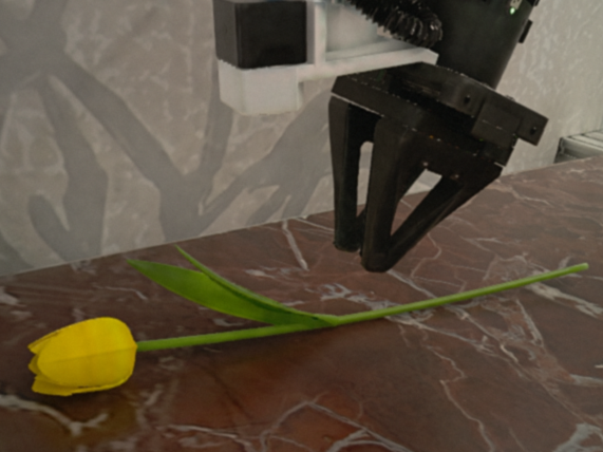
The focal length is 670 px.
If I'm looking through this camera, how far away is the yellow tulip @ (82,364)?
[A] 44.0 centimetres
[B] 28.8 centimetres
[C] 18.8 centimetres
[B] 28.8 centimetres
Identify the one closer to the camera: the point at (40,392) or the point at (532,347).
[A] the point at (40,392)
[B] the point at (532,347)
[A] the point at (40,392)
the depth at the point at (357,76)?
[A] 32.6 centimetres
[B] 48.7 centimetres
[C] 108.3 centimetres
[D] 72.6 centimetres
[A] 32.6 centimetres
From where this photo was taken, how far away is the point at (224,318)?
[A] 21.7 centimetres
[B] 37.0 centimetres
[B] 37.0 centimetres
Please tell me the depth of the point at (436,288) as seen from the camera.
[A] 26.1 centimetres
[B] 42.1 centimetres
[C] 67.7 centimetres
[B] 42.1 centimetres
what's the real distance the yellow tulip @ (82,364) to the point at (436,288)
[A] 22.3 centimetres
[B] 32.2 centimetres
[A] 22.3 centimetres
What's the distance to the point at (459,95) from the camera position?
[A] 27.4 centimetres
[B] 55.4 centimetres
[A] 27.4 centimetres
